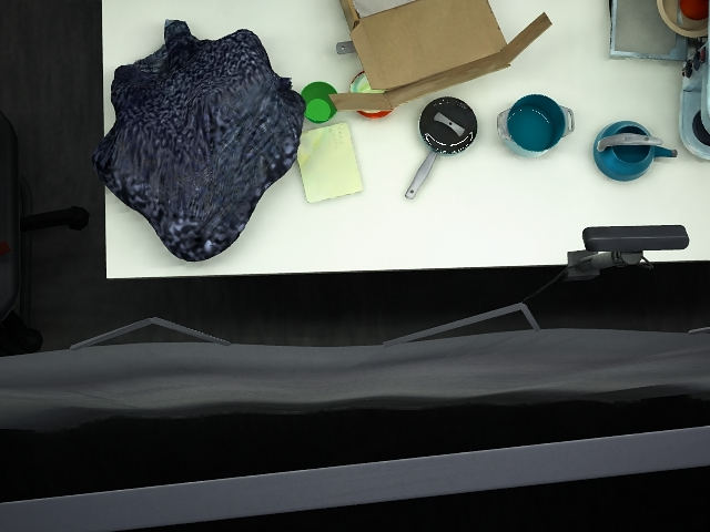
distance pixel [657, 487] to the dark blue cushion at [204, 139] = 1.57 m
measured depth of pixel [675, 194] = 2.75 m
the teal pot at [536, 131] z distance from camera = 2.75 m
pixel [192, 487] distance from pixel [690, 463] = 0.33 m
